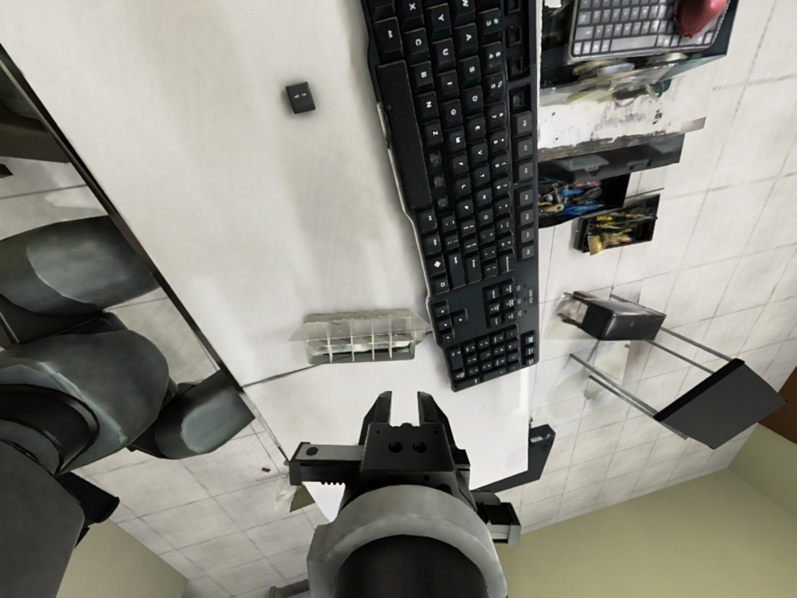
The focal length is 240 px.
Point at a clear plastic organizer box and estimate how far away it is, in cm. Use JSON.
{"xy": [366, 332], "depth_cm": 21.1}
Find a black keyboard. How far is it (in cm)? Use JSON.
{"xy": [473, 60], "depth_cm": 19.0}
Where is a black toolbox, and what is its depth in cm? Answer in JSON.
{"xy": [619, 193], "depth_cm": 95.4}
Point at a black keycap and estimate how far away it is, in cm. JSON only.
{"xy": [302, 100], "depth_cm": 18.9}
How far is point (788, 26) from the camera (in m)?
0.89
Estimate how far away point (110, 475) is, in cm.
117.8
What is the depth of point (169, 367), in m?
1.01
